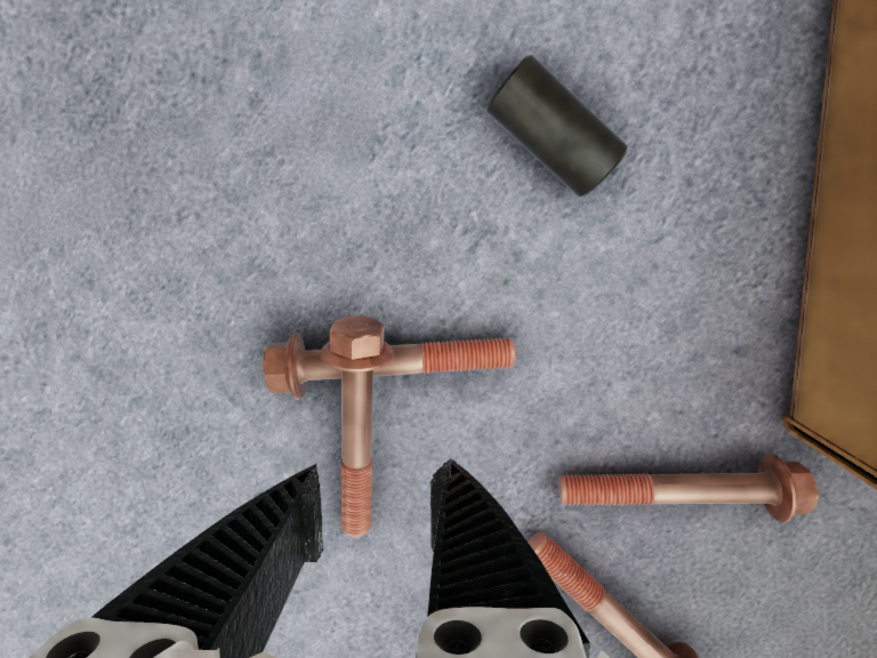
Query: Tell me the horizontal and vertical moves to align the end effector with the copper bolt at (353,338).
Result: 1.8 centimetres to the left, 3.5 centimetres up
Query: Is the separation between the dark sleeve at (540,115) and the tool tip below 5 centimetres?
Result: no
Query: Is the gripper pointing at the spot at pixel (307,596) tightly enough, meaning within 4.5 centimetres?
Result: no
Query: In camera terms, does the TCP go up or down to point at the spot at pixel (830,600)?
Result: down
Query: Should you shift left or right to be lined up with the spot at pixel (163,419)?
Result: left
Query: Is the spot at pixel (830,600) left or right of the robot hand?
Result: right
Query: Estimate how much forward motion is left before the fingertips draw even with the copper bolt at (353,338).
Result: 1.5 centimetres
Query: How much reach is still needed along the approach axis to get level with the spot at pixel (307,596)?
Result: 4.3 centimetres
